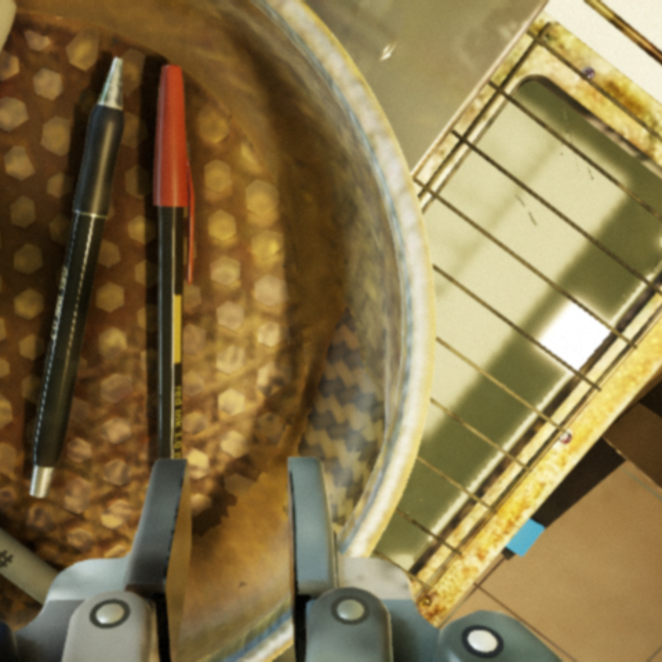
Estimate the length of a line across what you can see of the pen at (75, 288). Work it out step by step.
Real span ≈ 14.4 cm
Edges: (38, 497), (118, 58)
Span in the image = √((118 − 38)² + (497 − 58)²) = 446 px
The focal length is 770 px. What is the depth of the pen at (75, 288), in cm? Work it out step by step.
Distance from the camera = focal length × real span ÷ span in the image = 770 × 14.4 ÷ 446 = 24.9 cm
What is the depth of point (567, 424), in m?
0.38
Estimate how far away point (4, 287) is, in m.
0.26
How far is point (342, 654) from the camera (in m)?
0.11
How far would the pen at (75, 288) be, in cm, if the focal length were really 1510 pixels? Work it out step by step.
Distance from the camera = focal length × real span ÷ span in the image = 1510 × 14.4 ÷ 446 = 48.8 cm
